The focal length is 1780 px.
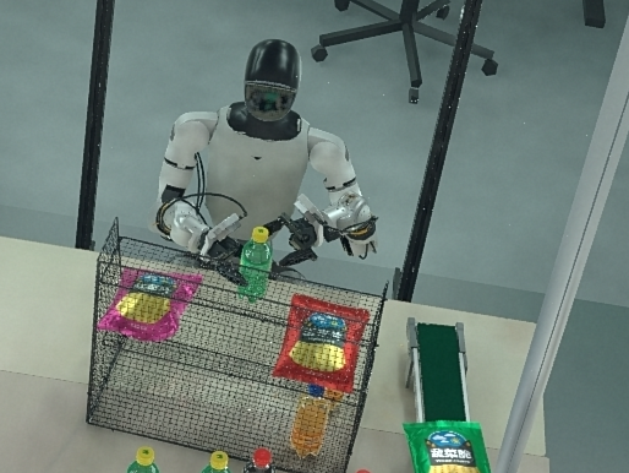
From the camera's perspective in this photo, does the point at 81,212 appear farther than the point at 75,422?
Yes

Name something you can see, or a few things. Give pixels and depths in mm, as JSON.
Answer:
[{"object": "black wire rack", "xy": [110, 262], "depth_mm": 3096}, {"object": "green conveyor", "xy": [439, 390], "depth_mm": 3455}, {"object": "green chip bag", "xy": [436, 452], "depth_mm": 3281}]

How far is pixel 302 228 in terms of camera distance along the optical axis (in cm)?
348.4

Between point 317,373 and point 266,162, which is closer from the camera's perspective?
point 317,373

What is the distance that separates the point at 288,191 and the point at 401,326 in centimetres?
36.7

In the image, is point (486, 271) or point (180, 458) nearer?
point (180, 458)

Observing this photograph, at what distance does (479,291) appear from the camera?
5110 millimetres

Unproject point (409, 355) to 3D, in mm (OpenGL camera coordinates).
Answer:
(188, -237, -3542)

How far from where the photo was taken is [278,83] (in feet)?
11.47

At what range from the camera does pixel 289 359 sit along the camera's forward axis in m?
3.22

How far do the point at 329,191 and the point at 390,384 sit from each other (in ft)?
1.40

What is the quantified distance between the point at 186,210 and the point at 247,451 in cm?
52.5

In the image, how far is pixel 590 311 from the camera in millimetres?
5111

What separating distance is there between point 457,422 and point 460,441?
0.06 metres

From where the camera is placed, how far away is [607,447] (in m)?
4.67

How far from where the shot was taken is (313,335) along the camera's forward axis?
311.2cm

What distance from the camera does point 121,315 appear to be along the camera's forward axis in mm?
3215

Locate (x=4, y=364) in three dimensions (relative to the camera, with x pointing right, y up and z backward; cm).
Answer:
(-59.6, -24.6, -343.8)
